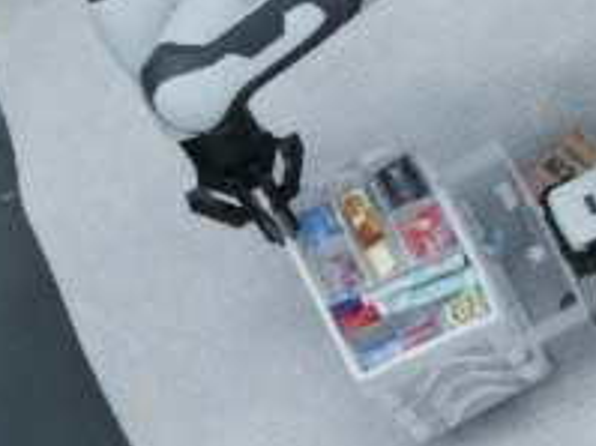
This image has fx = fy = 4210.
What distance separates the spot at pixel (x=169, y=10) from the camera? 3.90 metres
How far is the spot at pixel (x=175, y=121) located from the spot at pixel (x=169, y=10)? 0.12 metres
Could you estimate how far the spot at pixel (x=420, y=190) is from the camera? 4.11 metres
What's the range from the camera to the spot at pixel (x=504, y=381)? 4.22 metres
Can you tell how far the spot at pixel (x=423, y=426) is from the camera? 4.21 metres
